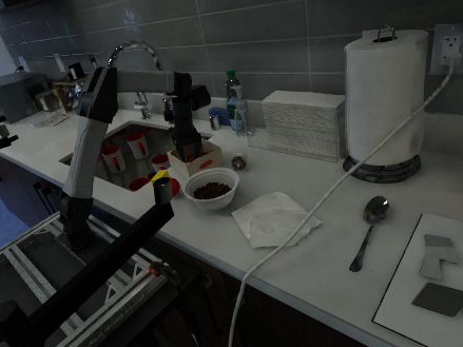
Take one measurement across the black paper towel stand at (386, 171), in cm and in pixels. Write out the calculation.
True size ~ 15.3 cm
Opposite edges: (357, 178), (420, 165)
Size in pixels = sqrt((420 - 357)**2 + (178 - 165)**2) = 64 px
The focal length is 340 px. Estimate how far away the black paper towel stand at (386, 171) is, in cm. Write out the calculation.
Depth = focal length * true size / size in pixels = 340 * 15.3 / 64 = 81.3 cm
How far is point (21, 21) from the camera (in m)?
2.17
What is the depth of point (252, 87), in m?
1.19
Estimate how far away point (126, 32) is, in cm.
151.1
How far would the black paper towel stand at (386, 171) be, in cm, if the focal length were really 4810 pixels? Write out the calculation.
Depth = focal length * true size / size in pixels = 4810 * 15.3 / 64 = 1149.9 cm
